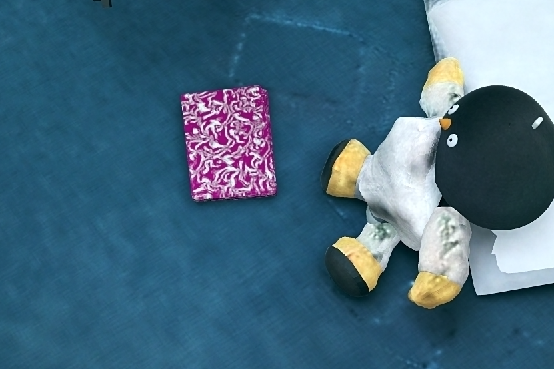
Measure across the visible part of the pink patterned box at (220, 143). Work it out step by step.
Physical size ~ 5.7 cm
Opposite edges: (186, 147), (268, 138)
Size in pixels = sqrt((268 - 186)**2 + (147 - 138)**2) = 82 px
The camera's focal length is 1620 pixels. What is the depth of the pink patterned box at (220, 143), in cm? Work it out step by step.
Depth = focal length * physical size / size in pixels = 1620 * 5.7 / 82 = 112.6 cm
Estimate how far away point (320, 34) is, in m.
1.166
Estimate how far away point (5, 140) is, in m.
1.125
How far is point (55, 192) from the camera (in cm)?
110.1
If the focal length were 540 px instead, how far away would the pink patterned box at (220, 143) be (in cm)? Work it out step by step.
Depth = focal length * physical size / size in pixels = 540 * 5.7 / 82 = 37.5 cm
